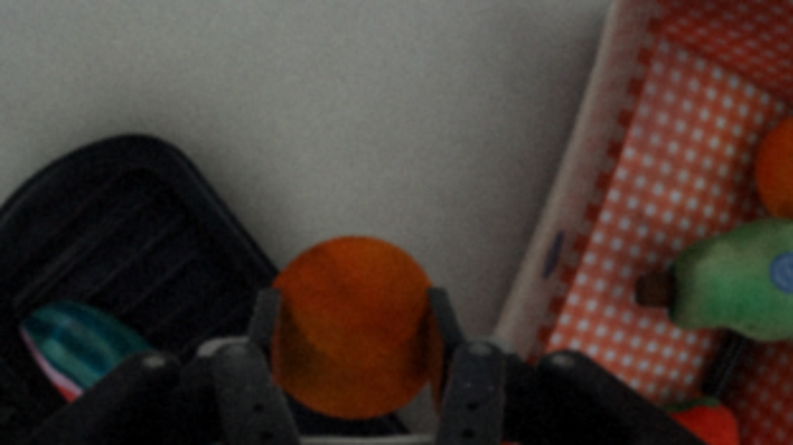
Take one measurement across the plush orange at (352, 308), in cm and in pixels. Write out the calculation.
Actual span ≈ 5.3 cm
Edge pixels: (352, 236), (352, 418)
Span in pixels = 418 − 236 = 182 px
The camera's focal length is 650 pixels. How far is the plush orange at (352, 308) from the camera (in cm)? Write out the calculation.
Depth = focal length × actual span / span in pixels = 650 × 5.3 / 182 = 18.9 cm
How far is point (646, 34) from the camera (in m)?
0.18
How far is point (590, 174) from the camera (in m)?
0.20
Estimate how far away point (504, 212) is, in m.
0.29
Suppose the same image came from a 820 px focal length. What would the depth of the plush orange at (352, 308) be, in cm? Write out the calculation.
Depth = focal length × actual span / span in pixels = 820 × 5.3 / 182 = 23.9 cm
